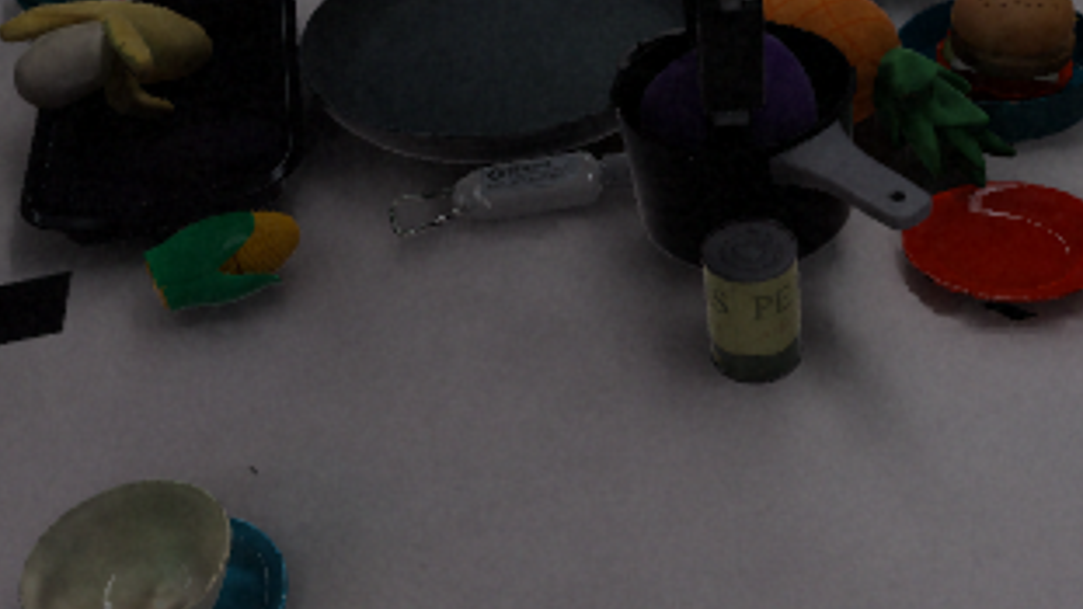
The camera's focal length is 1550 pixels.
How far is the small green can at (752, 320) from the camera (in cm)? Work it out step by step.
Real span ≈ 7.5 cm
Opposite edges: (746, 215), (757, 382)
Span in pixels = sqrt((757 - 746)^2 + (382 - 215)^2) = 167 px
Depth = focal length * real span / span in pixels = 1550 * 7.5 / 167 = 69.6 cm
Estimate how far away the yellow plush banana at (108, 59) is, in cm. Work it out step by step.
Real span ≈ 11.4 cm
Opposite edges: (17, 59), (208, 59)
Span in pixels = 208 - 17 = 191 px
Depth = focal length * real span / span in pixels = 1550 * 11.4 / 191 = 92.5 cm
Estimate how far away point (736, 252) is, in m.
0.680
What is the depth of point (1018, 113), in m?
0.804
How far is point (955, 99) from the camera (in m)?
0.778
